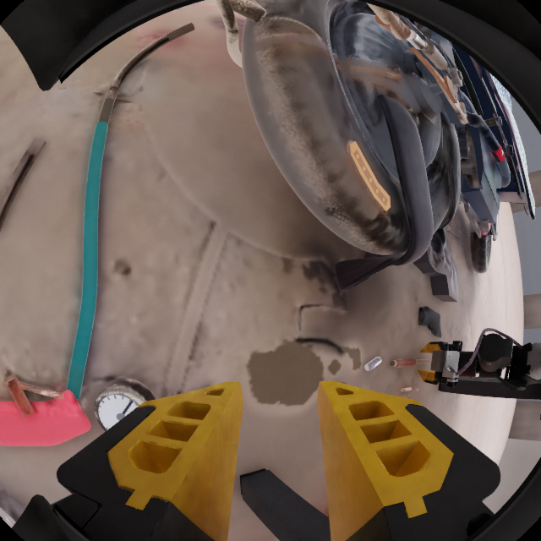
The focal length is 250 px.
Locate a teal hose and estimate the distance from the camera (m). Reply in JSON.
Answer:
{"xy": [72, 385], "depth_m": 0.168}

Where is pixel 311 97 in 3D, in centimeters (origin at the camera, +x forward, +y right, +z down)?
(13.8, 2.7, -11.4)

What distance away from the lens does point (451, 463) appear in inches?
1.15

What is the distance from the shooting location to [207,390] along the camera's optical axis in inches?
3.02

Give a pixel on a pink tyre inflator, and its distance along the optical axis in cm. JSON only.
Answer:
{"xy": [54, 431], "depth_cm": 14.0}

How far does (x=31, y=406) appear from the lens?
0.136 metres

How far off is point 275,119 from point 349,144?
5.5cm

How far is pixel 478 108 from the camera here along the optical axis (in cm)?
59.3

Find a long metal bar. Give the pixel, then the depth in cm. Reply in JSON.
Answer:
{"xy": [15, 183], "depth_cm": 15.7}

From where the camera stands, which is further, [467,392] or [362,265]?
[467,392]

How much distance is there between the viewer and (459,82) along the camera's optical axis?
156 mm

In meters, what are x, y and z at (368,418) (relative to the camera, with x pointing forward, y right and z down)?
(0.066, 0.031, 0.047)

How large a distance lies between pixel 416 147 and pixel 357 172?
0.081m

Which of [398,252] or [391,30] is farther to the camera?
[398,252]

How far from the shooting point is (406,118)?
17.3 cm

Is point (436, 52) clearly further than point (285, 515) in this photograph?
No

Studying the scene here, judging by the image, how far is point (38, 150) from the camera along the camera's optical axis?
0.563ft

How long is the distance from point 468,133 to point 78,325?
27.21 inches

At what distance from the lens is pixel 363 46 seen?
15.3 centimetres

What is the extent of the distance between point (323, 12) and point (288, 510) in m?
0.473
